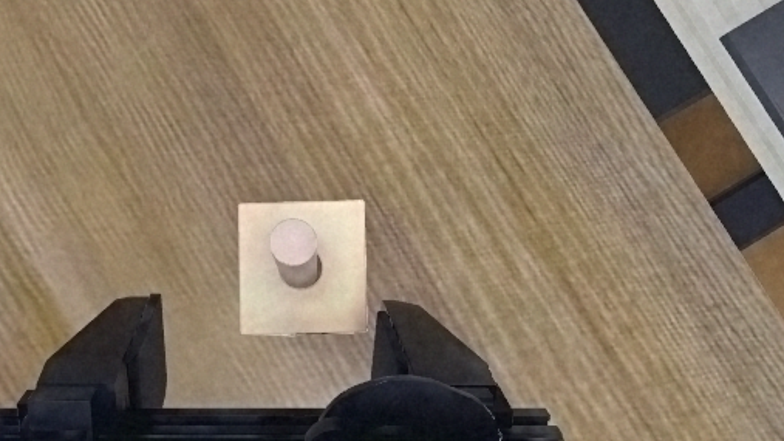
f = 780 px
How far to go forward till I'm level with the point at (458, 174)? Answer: 13.5 centimeters.
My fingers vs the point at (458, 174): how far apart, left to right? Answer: 7.2 centimeters right.
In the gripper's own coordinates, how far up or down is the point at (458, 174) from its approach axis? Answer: 1.1 centimeters up.
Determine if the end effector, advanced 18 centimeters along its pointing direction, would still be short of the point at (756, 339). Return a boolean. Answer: False
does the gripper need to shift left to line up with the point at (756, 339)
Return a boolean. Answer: False
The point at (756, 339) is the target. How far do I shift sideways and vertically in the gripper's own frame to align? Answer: 18.4 centimeters right, 4.7 centimeters down.
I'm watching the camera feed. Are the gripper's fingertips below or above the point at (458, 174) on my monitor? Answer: Below.
